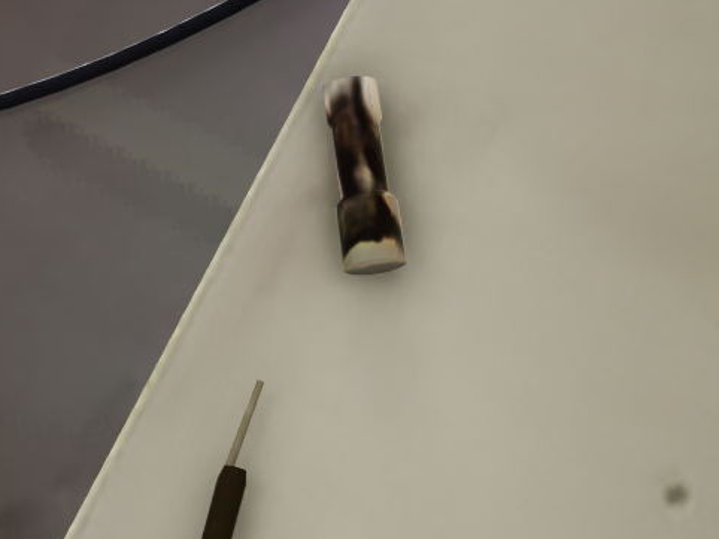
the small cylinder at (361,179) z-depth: 776 mm
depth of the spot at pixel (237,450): 774 mm
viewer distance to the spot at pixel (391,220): 775 mm
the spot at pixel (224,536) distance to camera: 768 mm
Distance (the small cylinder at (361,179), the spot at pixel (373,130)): 10 mm
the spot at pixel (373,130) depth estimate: 780 mm
